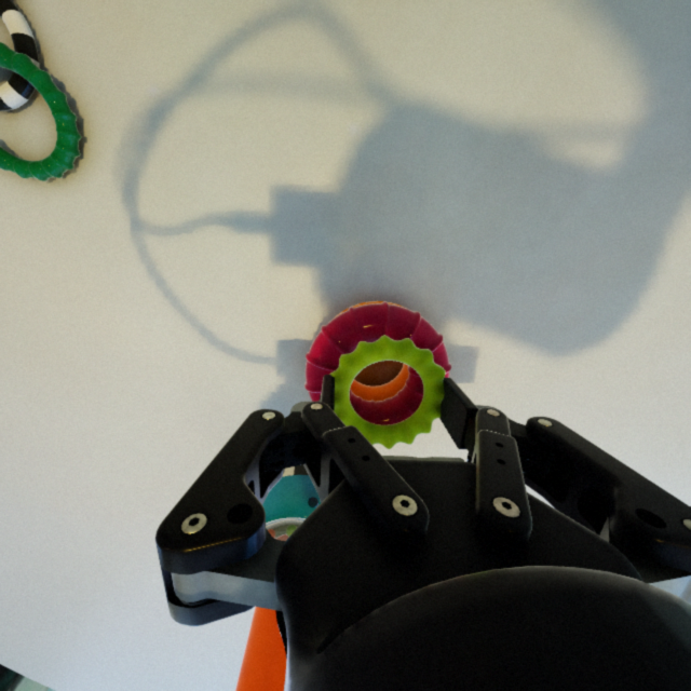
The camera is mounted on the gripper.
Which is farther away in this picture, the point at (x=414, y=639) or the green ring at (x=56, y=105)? the green ring at (x=56, y=105)
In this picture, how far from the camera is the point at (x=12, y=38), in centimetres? approx. 15.7 centimetres
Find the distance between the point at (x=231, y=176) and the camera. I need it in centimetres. approx. 18.6 centimetres
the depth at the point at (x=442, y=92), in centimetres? approx. 17.4 centimetres
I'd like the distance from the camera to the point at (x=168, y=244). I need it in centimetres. approx. 19.8 centimetres
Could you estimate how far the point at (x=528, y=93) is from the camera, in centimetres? approx. 17.4 centimetres
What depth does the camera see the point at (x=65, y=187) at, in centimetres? approx. 18.7 centimetres
